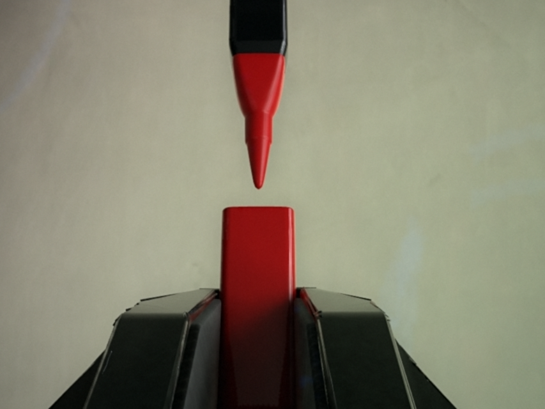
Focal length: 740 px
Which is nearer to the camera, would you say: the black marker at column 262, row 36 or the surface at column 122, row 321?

surface at column 122, row 321

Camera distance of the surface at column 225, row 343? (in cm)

9.9

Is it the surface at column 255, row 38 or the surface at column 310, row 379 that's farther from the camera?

surface at column 255, row 38

